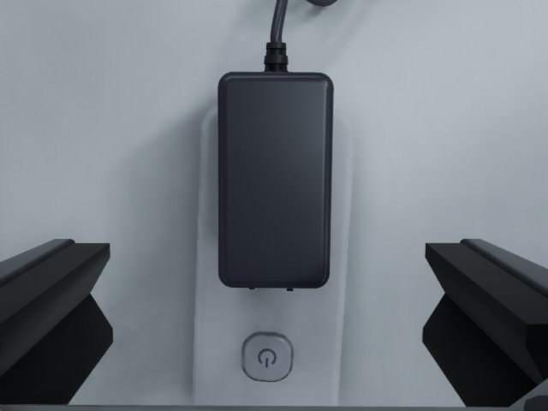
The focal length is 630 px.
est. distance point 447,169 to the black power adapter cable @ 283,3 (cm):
9.1
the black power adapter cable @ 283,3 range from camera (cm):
19.1
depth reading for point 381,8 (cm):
22.9
